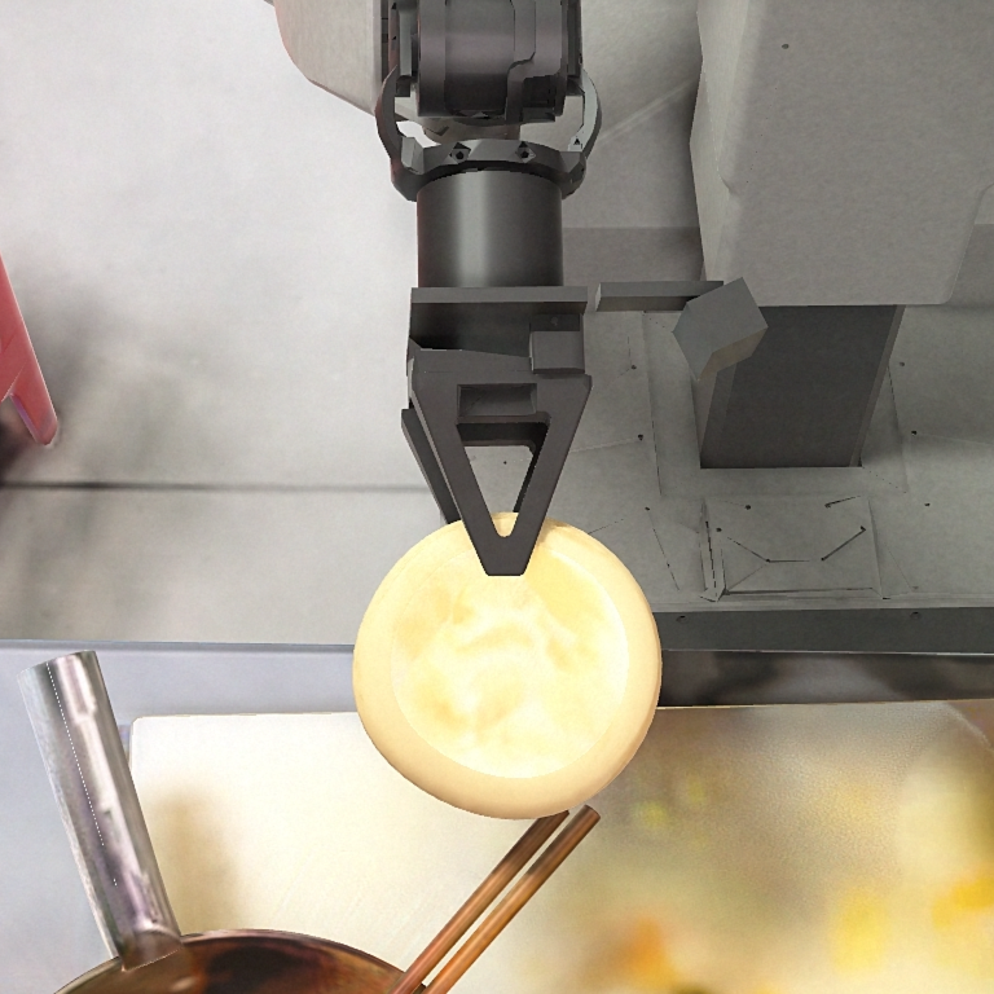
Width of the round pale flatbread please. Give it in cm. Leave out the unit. 11.4
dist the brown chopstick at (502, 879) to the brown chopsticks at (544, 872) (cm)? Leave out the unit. 1.6
